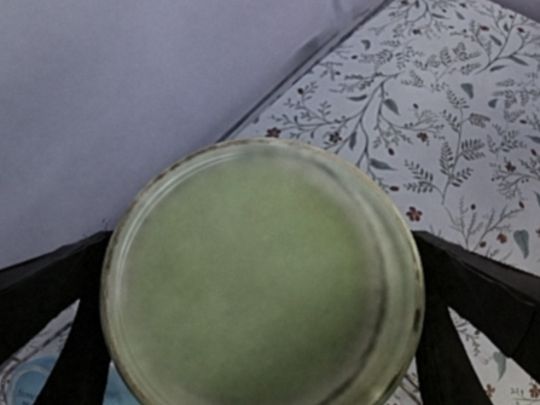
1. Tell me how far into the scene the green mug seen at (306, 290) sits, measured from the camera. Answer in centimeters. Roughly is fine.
Roughly 6cm.
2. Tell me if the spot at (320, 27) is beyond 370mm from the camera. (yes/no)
Yes.
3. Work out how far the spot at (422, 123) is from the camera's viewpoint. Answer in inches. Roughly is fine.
Roughly 17in.
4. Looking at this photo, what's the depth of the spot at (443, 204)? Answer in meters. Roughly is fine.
Roughly 0.38m.
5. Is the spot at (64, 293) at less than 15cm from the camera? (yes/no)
Yes.
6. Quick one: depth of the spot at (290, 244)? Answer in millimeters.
Roughly 67mm.
